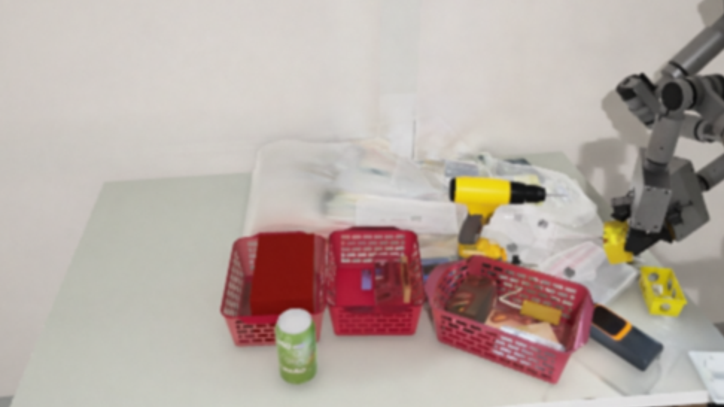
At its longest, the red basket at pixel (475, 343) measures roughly eleven inches.
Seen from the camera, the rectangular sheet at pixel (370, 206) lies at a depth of fifty-four inches.
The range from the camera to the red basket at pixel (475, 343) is forty-three inches.
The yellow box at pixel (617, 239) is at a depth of forty-six inches.
